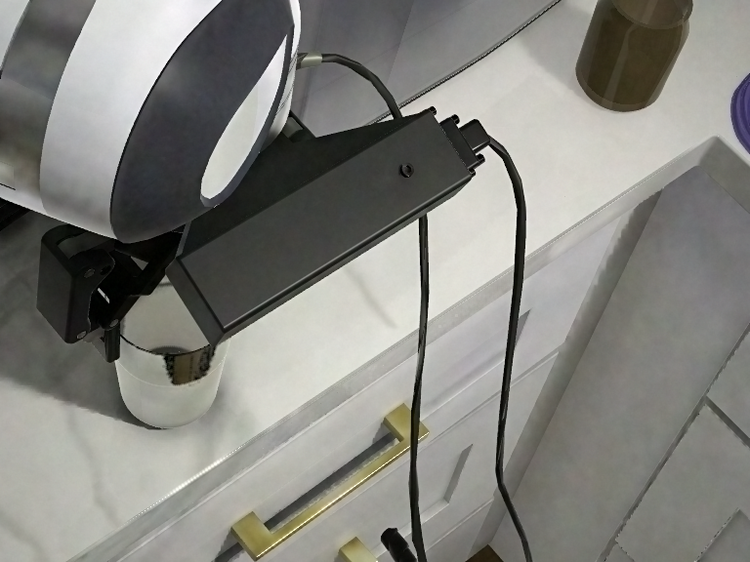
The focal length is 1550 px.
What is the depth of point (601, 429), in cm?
141.2
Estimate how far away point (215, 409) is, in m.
0.876
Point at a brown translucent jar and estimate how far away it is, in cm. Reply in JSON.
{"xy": [635, 39], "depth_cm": 97.6}
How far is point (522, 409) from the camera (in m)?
1.275
